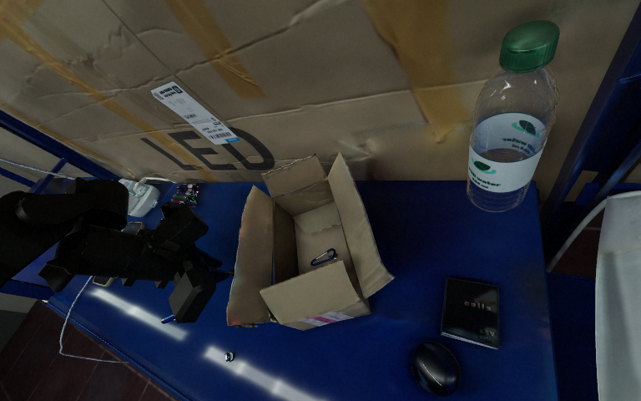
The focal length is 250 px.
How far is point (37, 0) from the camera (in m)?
0.30
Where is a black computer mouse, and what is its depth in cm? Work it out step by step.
Position in the image: (434, 365)
Opposite edges: (419, 385), (451, 353)
Size in pixels = √((451 − 419)² + (385 − 353)²) = 45 px
Real size ≈ 4.9 cm
Distance = focal length × real size / size in pixels = 250 × 4.9 / 45 = 27.2 cm
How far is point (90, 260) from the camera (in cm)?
27.9
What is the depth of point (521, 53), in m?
0.17
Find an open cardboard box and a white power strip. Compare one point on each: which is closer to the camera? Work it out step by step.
Open cardboard box: at (334, 287), depth ≈ 28.5 cm
White power strip: at (141, 211), depth ≈ 69.5 cm
Compare the depths: 28.5 < 69.5
Closer to the camera: open cardboard box
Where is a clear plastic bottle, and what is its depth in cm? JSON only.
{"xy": [496, 143], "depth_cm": 21.9}
